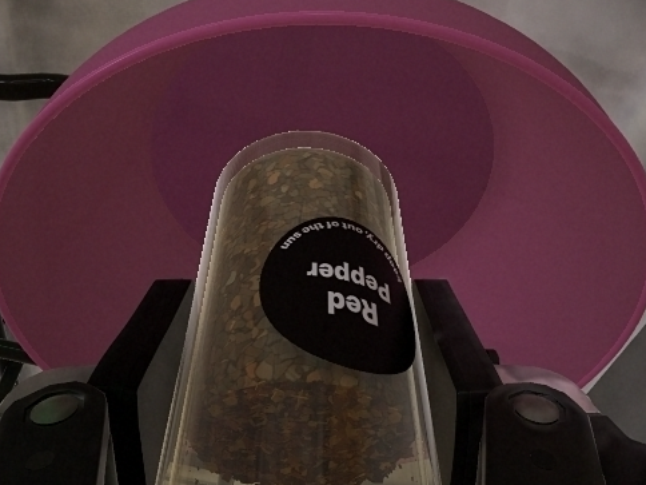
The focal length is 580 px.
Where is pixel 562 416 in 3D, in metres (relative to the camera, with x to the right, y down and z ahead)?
(0.027, 0.020, 0.068)

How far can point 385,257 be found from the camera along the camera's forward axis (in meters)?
0.105

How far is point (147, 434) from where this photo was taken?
8.2cm

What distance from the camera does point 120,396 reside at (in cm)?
7.7

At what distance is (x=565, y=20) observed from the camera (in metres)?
0.162

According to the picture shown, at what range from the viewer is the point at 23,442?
63 mm

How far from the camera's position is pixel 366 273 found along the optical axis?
3.88 inches

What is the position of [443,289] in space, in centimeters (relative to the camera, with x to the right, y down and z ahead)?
(2.1, 0.8, 10.5)

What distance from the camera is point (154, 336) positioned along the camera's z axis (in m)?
0.089

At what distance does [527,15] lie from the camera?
0.162m

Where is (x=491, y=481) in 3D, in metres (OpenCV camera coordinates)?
(0.016, 0.023, 0.059)

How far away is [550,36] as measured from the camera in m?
0.165

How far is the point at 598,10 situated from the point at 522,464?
0.469ft

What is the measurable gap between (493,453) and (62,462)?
1.73 inches
